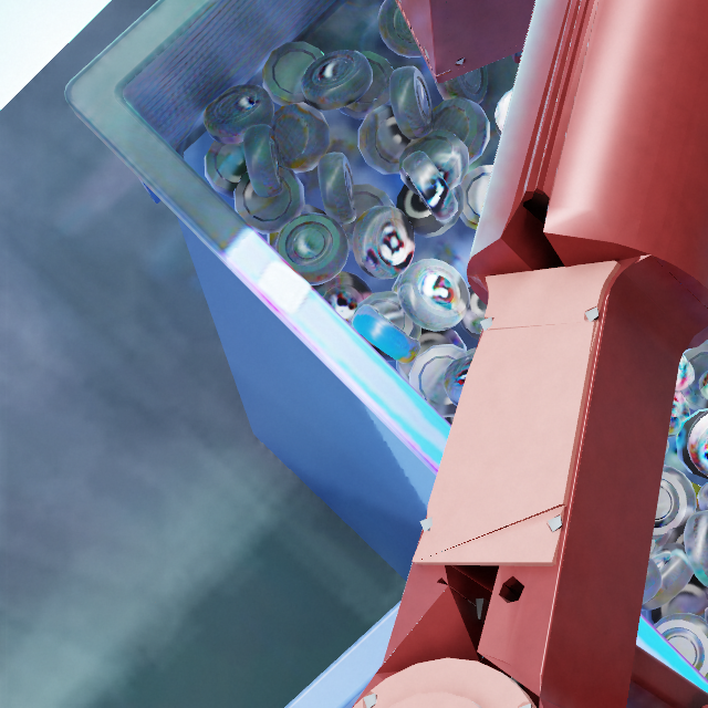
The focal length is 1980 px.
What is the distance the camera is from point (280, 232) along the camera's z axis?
931 mm

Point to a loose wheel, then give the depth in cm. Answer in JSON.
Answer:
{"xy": [422, 290], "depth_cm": 91.4}

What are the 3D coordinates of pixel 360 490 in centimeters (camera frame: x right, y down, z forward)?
(0.4, 8.6, 124.3)

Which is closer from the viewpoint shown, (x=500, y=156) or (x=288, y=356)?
(x=500, y=156)

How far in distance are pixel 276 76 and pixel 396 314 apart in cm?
13.4

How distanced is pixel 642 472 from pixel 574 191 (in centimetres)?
6.4

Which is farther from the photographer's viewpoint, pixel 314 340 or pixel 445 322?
pixel 445 322

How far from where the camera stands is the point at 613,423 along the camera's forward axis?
1.402 feet

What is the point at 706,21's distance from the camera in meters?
0.45

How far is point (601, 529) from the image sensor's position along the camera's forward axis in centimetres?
41.9

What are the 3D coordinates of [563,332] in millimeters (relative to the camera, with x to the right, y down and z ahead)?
(46, -5, 433)

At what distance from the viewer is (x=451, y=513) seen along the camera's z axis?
0.43 meters

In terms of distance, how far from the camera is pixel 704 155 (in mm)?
443

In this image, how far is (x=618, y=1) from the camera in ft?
1.49

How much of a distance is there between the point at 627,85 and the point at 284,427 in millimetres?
859

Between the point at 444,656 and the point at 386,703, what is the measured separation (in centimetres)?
1.6

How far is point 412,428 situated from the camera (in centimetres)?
83.5

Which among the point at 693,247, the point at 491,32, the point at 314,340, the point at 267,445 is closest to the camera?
the point at 693,247
